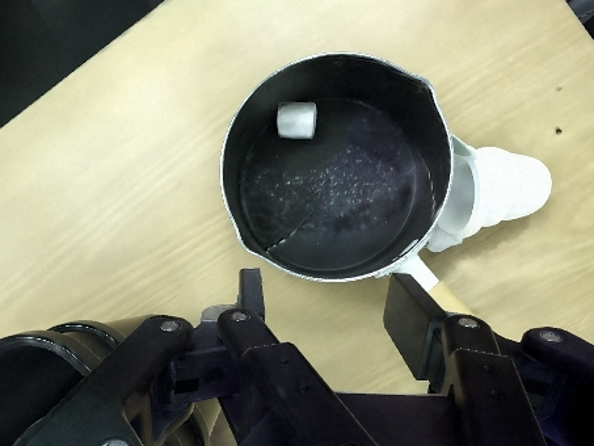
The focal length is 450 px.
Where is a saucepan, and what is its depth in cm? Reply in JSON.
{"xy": [274, 196], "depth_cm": 40.2}
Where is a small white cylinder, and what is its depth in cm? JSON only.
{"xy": [303, 127], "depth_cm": 37.4}
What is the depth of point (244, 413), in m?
0.104
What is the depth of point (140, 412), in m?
0.097
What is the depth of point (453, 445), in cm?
8.2
